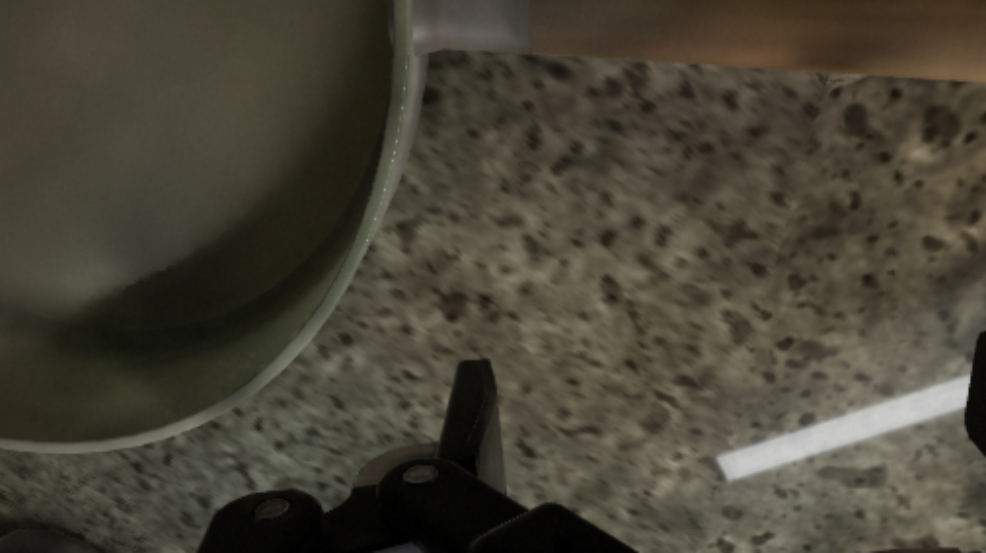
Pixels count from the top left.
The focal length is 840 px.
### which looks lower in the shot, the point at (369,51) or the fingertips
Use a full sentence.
The fingertips are lower in the shot.

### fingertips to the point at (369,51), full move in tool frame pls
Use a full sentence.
To touch the point at (369,51), the robot must shift its gripper 90 mm to the left, 49 mm up and 113 mm forward.

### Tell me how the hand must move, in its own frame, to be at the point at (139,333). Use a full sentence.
The TCP reaches the point at (139,333) after a tool-frame translation of 186 mm to the left, 51 mm down and 130 mm forward.

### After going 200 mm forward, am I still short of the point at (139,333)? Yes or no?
no

